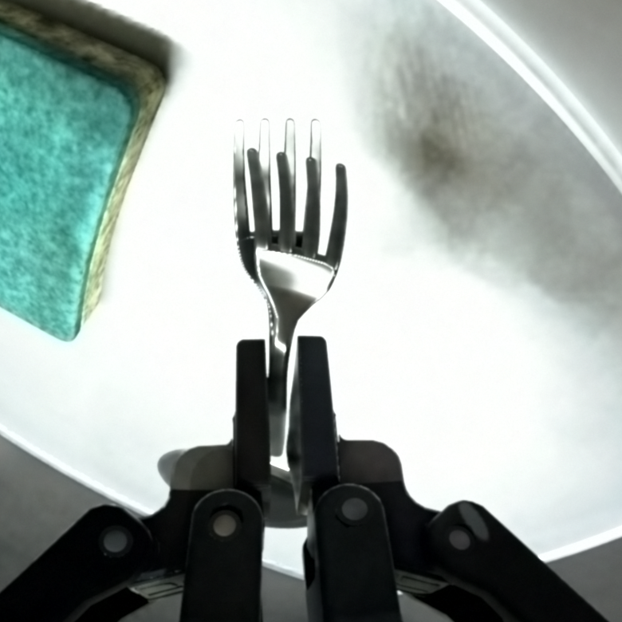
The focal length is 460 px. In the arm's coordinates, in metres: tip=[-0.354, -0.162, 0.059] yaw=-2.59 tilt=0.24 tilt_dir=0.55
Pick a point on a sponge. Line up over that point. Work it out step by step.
Sponge: at (3, 148)
Spot straight below the gripper: (303, 265)
Offset right in the picture ≈ -0.081 m
Offset up in the picture ≈ 0.043 m
Picture right, in the arm's axes = (cos(yaw), sin(yaw)) = (cos(-2.59), sin(-2.59)) = (-0.852, -0.524)
Picture up, in the arm's axes = (-sin(yaw), cos(yaw)) = (0.524, -0.852)
Move = offset right × picture right + offset up × picture up = -0.081 × (-0.852, -0.524) + 0.043 × (0.524, -0.852) = (0.092, 0.006) m
Goal = tip + move = (-0.354, -0.162) + (0.092, 0.006) = (-0.262, -0.156) m
Length of the move = √(0.092² + 0.006²) = 0.092 m
Lined up to begin with (within 0.02 m)? 0.092 ≥ 0.02, so no
